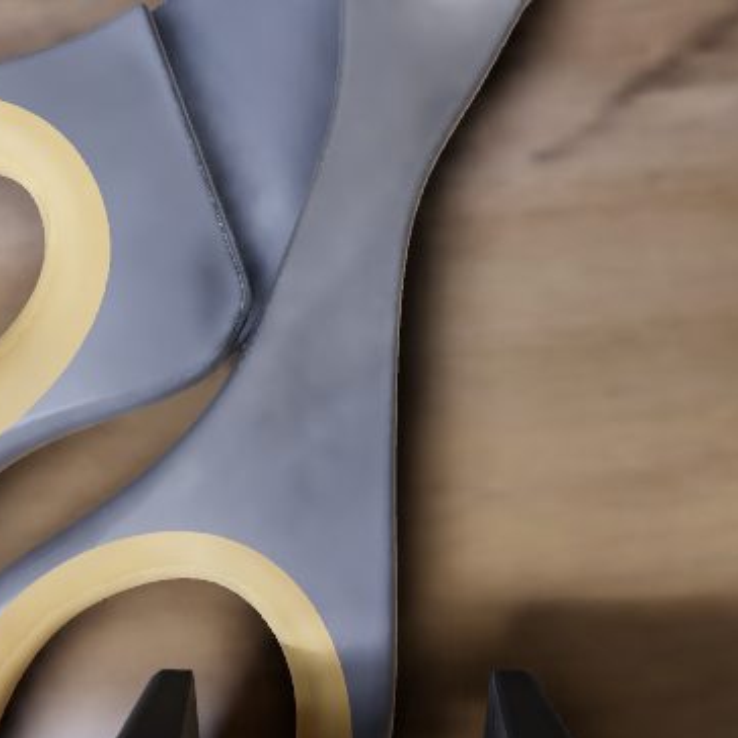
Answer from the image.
Would the gripper have to move left or right to meet the grey scissors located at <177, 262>?
Answer:
Relative to the end effector, the grey scissors falls on the left.
How far away from the viewer does the grey scissors sit in inches?
Answer:
Looking through the camera, the grey scissors are about 4.7 in away.
Camera distance of pixel <43, 422> in inches?
Answer:
The camera is separated from pixel <43, 422> by 4.7 in.
Fingertips to pixel <653, 29>, what's the distance in inches?
Answer:
Right now, pixel <653, 29> is 2.6 in from the gripper tips.
In this picture, pixel <43, 422> is left of the gripper or right?
Answer:
Pixel <43, 422> is positioned to the gripper's left.
